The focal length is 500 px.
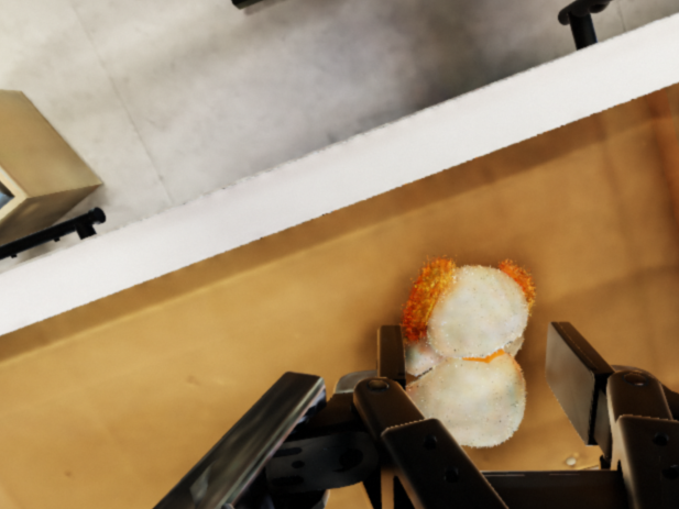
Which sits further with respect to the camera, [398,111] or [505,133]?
[398,111]

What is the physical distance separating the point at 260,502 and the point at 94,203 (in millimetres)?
664

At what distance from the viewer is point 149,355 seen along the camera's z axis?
0.631ft

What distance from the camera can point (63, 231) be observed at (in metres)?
0.522

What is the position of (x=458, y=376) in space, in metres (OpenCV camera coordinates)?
(0.037, 0.037, 0.148)

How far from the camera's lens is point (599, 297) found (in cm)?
17.2

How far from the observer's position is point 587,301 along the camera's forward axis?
0.173 metres

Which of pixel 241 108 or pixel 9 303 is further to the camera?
pixel 241 108

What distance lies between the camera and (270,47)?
0.613m

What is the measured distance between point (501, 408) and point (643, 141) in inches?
3.95

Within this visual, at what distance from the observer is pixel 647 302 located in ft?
0.562

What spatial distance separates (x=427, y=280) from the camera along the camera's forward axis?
0.487ft

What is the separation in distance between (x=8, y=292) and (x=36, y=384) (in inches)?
4.46

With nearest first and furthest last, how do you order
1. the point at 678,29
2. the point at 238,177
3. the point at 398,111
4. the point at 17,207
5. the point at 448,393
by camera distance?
the point at 678,29
the point at 448,393
the point at 17,207
the point at 398,111
the point at 238,177

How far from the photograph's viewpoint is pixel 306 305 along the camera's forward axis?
0.182 metres

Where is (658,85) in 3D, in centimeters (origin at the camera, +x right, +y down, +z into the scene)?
(5.7, -3.0, 8.2)

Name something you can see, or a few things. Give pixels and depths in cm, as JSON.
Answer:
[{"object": "small white toy", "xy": [462, 314], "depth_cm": 14.2}]

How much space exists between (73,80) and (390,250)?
2.023 ft
